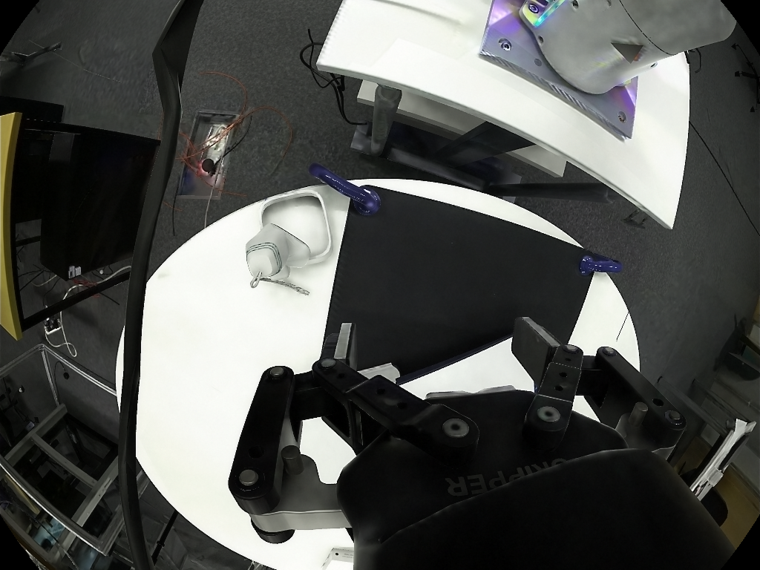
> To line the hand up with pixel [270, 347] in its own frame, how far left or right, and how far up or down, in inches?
7.2in to the left, 5.2in down
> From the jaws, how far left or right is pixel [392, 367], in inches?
0.4in to the left
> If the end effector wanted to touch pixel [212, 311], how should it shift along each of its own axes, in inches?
10.4in to the left, 3.1in down, 8.3in forward
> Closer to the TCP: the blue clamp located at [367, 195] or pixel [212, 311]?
the blue clamp located at [367, 195]
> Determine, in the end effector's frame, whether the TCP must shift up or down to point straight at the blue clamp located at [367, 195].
up
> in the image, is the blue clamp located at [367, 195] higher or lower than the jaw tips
higher
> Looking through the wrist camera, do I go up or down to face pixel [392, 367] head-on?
down
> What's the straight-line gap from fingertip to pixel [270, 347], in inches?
12.1in
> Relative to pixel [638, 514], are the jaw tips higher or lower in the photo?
higher
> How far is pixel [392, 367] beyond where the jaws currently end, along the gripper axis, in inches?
7.8in
